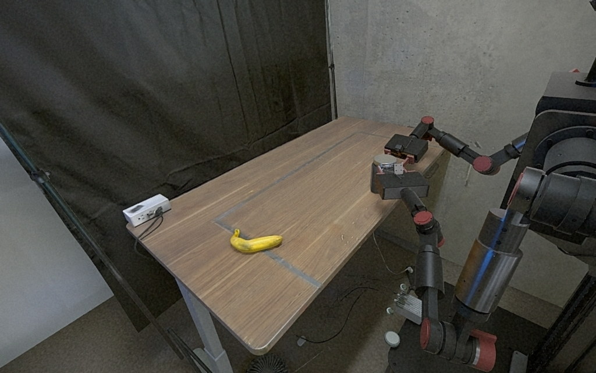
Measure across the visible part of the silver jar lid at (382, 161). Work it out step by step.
Real size ≈ 8.1 cm
Edges: (373, 161), (396, 161)
Size in pixels = 396 − 373 = 23 px
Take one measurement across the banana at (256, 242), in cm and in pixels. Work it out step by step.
Real size ≈ 14.0 cm
Edges: (230, 238), (274, 246)
Size in pixels = √((274 − 230)² + (246 − 238)²) = 45 px
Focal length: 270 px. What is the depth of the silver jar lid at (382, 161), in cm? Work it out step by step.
Distance from the camera = focal length × real size ÷ size in pixels = 270 × 8.1 ÷ 23 = 95.1 cm
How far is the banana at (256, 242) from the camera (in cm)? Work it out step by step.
Distance from the camera = focal length × real size ÷ size in pixels = 270 × 14.0 ÷ 45 = 84.0 cm
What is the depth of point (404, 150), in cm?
107.0
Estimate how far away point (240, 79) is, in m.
1.222
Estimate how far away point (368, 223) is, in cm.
90.3
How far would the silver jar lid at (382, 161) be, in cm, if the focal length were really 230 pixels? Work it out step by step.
Distance from the camera = focal length × real size ÷ size in pixels = 230 × 8.1 ÷ 23 = 81.0 cm
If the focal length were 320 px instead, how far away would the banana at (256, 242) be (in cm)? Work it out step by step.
Distance from the camera = focal length × real size ÷ size in pixels = 320 × 14.0 ÷ 45 = 99.6 cm
